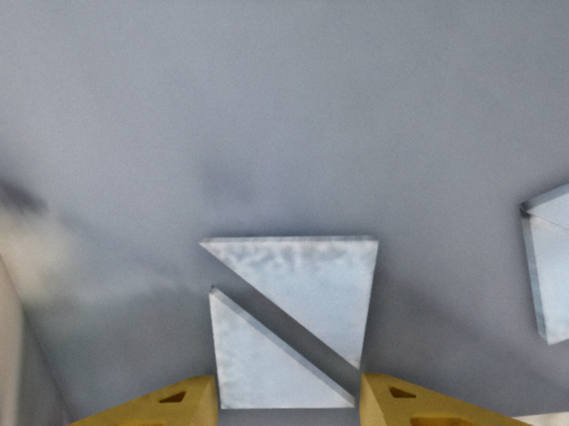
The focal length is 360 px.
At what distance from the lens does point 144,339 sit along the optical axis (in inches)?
3.25

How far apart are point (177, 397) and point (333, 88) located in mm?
69

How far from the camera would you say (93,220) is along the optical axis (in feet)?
0.237

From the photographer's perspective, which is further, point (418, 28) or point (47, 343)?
point (47, 343)

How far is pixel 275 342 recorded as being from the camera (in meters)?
0.079

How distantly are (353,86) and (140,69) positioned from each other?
3.7cm

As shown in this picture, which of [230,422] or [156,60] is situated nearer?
[156,60]

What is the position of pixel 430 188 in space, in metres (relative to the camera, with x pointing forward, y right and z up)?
(0.070, 0.028, 0.005)

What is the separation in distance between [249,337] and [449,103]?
6.1 centimetres

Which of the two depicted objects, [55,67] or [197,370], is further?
[197,370]

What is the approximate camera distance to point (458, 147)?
0.220 feet

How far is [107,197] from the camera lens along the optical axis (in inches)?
2.78

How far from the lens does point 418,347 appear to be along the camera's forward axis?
0.274ft

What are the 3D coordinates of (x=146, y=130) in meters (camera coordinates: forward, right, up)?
(0.066, -0.025, 0.015)

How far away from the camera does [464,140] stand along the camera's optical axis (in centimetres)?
6.7

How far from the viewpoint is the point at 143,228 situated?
73 mm

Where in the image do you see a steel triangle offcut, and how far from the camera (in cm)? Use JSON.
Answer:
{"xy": [271, 373], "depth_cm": 8.2}

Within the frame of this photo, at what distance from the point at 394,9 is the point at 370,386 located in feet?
0.235
